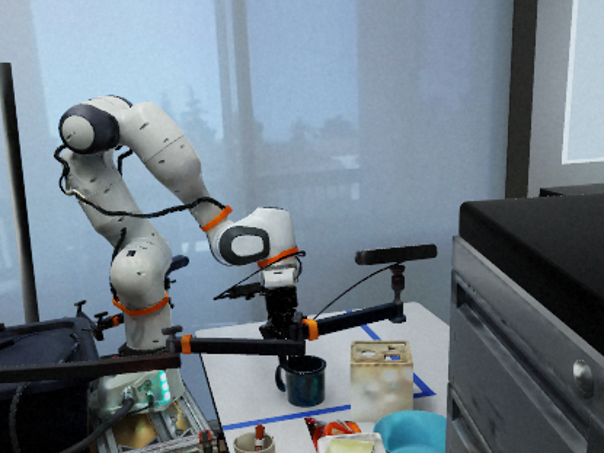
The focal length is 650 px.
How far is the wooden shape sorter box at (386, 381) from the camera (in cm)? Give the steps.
Physical size ≈ 13.9 cm
Opposite edges: (350, 381), (413, 381)
Apparent size = 413 − 350 = 63 px
Distance from the camera = focal length × physical size / apparent size = 650 × 13.9 / 63 = 143.4 cm
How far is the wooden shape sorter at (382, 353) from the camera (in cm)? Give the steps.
Physical size ≈ 11.6 cm
Opposite edges: (355, 353), (405, 353)
Apparent size = 405 − 355 = 50 px
Distance from the camera = focal length × physical size / apparent size = 650 × 11.6 / 50 = 150.8 cm
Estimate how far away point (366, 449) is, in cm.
110.3
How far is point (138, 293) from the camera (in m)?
1.417
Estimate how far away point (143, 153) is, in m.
1.367
